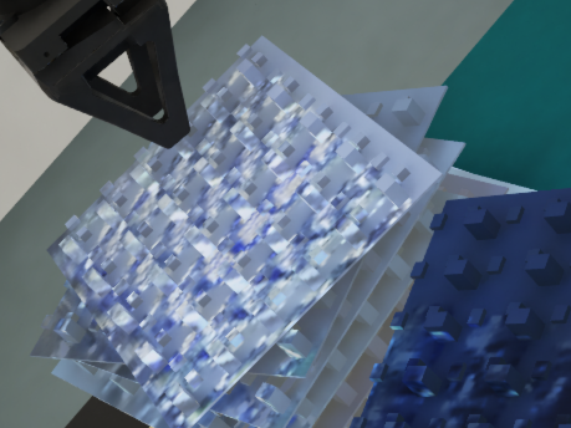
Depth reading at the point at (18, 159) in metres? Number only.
2.66
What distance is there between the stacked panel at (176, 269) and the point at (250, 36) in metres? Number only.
1.80
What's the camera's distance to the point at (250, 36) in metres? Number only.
2.56
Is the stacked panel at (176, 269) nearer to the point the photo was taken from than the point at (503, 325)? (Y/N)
N.
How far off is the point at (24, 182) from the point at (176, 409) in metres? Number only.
2.00
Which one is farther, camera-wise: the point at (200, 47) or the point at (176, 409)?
point at (200, 47)
